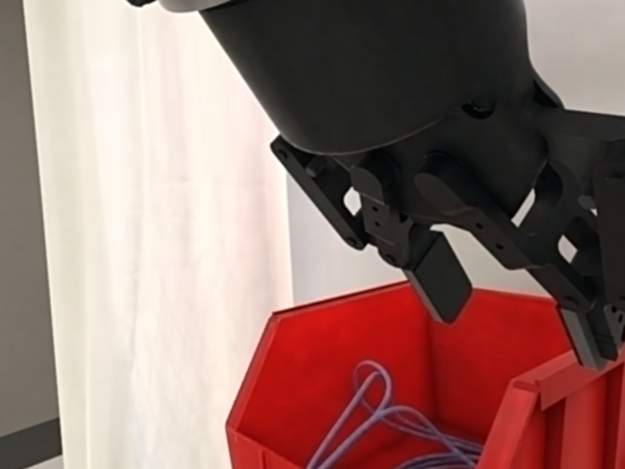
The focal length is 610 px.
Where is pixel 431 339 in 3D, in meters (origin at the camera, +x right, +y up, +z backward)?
(0.108, -0.096, -0.557)

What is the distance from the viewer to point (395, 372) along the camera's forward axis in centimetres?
52.8

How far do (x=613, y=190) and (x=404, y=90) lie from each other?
0.053 m

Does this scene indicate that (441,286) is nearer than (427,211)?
No

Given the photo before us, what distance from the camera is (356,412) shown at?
497 mm

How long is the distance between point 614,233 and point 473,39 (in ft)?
0.197

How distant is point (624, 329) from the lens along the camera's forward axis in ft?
0.674

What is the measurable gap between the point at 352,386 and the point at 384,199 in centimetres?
32.8

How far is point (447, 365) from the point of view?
54.5 cm

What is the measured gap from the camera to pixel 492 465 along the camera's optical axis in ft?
0.907

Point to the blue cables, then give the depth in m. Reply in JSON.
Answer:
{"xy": [381, 375], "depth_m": 0.416}

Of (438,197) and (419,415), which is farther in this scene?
(419,415)

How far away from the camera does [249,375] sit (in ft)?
1.446

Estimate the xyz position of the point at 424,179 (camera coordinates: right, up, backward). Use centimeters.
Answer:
(3.1, 1.5, -17.1)

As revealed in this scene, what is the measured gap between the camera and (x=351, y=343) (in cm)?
49.4

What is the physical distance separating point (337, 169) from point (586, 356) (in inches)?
4.37

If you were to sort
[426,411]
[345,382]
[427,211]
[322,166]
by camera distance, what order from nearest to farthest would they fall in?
1. [427,211]
2. [322,166]
3. [345,382]
4. [426,411]

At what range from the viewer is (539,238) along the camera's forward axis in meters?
0.176
